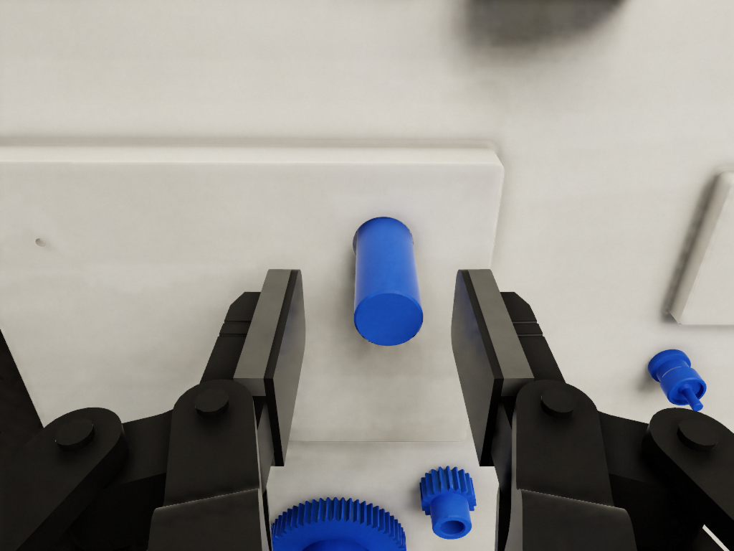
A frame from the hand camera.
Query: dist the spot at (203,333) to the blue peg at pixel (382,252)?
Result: 70 millimeters.
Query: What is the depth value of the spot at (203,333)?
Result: 171 millimeters.
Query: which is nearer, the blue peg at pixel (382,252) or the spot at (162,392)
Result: The blue peg at pixel (382,252).
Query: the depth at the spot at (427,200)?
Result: 147 millimeters.
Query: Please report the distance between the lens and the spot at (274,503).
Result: 237 millimeters.
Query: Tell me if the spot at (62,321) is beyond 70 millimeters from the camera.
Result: Yes.
